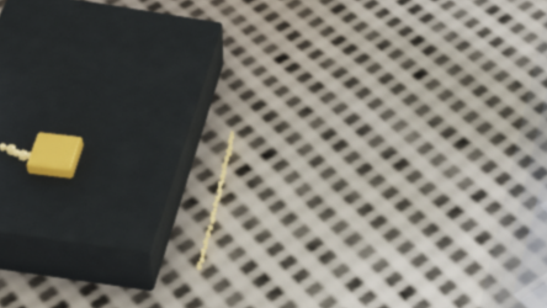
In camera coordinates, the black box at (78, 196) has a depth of 0.233 m.
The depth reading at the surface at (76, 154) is 0.237 m.
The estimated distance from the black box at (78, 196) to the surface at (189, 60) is 0.040 m.
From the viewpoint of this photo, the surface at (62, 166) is 0.235 m away.
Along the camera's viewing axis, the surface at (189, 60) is 0.257 m out.
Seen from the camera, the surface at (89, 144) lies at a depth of 0.242 m.
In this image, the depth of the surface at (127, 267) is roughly 0.229 m.
